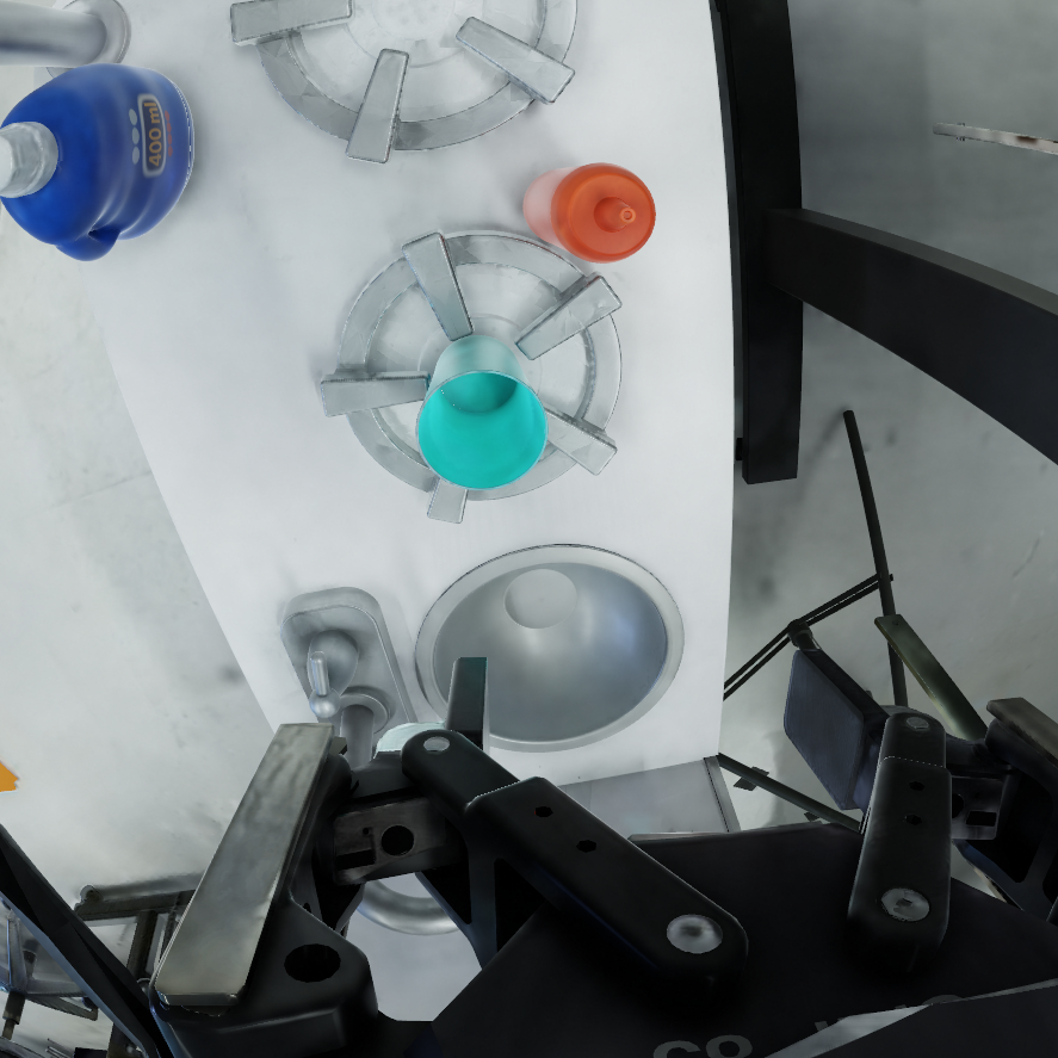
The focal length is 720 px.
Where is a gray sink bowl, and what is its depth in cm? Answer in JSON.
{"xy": [531, 614], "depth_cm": 49.2}
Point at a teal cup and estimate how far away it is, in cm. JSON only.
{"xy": [465, 401], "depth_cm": 31.8}
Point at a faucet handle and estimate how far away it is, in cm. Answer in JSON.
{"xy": [330, 649], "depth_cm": 37.6}
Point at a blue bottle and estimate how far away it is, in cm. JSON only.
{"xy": [125, 160], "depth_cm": 18.9}
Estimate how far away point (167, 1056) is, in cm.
6.9
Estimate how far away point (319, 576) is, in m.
0.387
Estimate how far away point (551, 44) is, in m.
0.226
